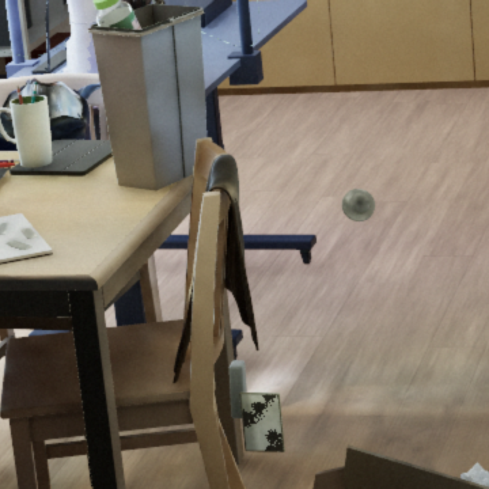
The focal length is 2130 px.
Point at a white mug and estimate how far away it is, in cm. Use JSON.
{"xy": [35, 133], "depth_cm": 481.9}
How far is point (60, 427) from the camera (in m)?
4.34
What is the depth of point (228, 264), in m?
4.44
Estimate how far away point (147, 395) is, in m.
4.32
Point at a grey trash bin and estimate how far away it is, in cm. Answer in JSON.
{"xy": [155, 125], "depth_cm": 457.9}
